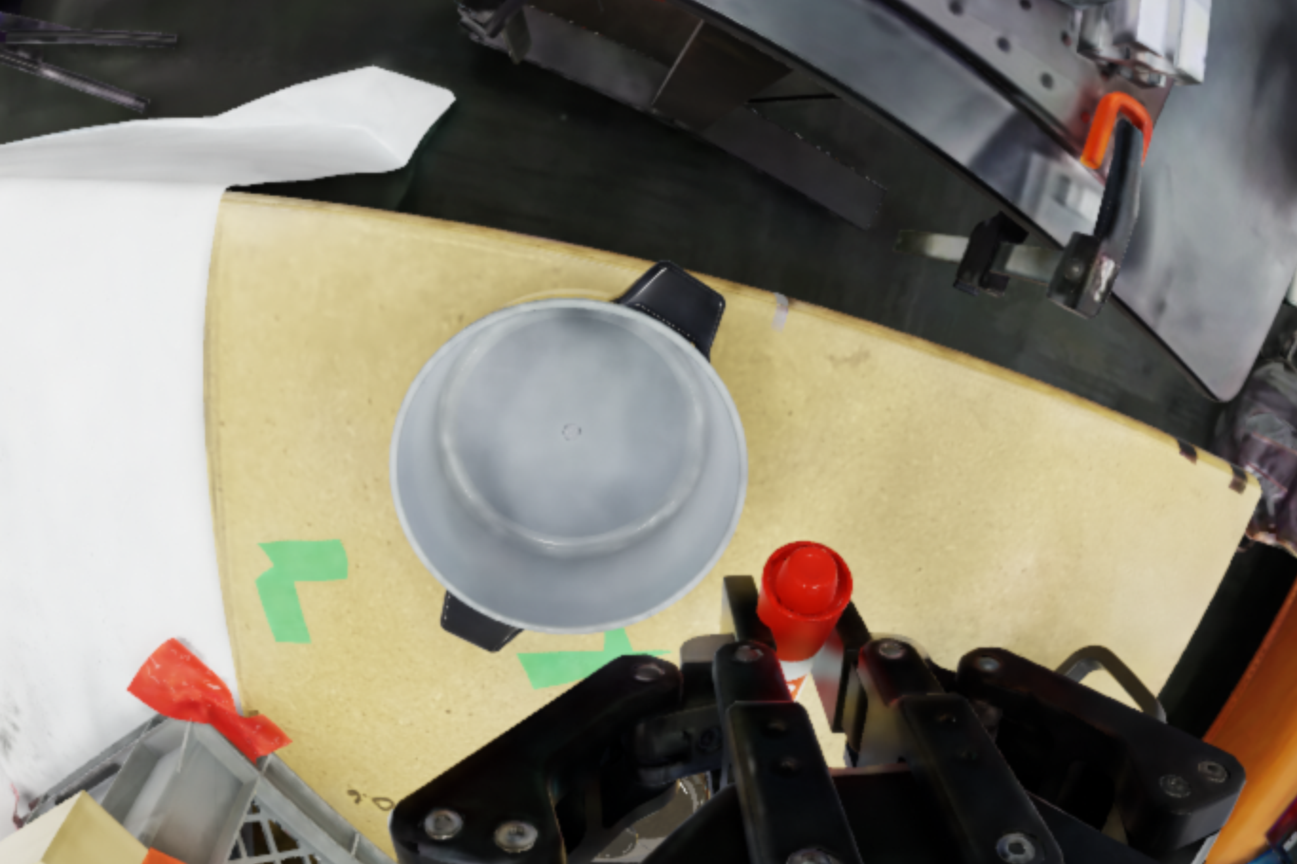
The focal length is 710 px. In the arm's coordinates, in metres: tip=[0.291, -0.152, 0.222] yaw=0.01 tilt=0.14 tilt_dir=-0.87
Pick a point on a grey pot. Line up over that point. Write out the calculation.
Grey pot: pixel (545, 456)
Spot straight below the gripper: (701, 437)
Error right in the picture ≈ -0.065 m
Error up in the picture ≈ -0.007 m
Picture right, in the arm's axes = (cos(yaw), sin(yaw)) = (cos(0.01), sin(0.01)) = (1.000, 0.010)
Picture up, in the arm's axes = (-sin(yaw), cos(yaw)) = (-0.010, 1.000)
Move = error right × picture right + error up × picture up = -0.065 × (1.000, 0.010) + (-0.007) × (-0.010, 1.000) = (-0.065, -0.008) m
Goal = tip + move = (0.291, -0.152) + (-0.065, -0.008) = (0.226, -0.160) m
Distance to move = √((-0.065)² + (-0.008)²) = 0.065 m
Lined up to begin with (within 0.02 m)? 0.065 ≥ 0.02, so no
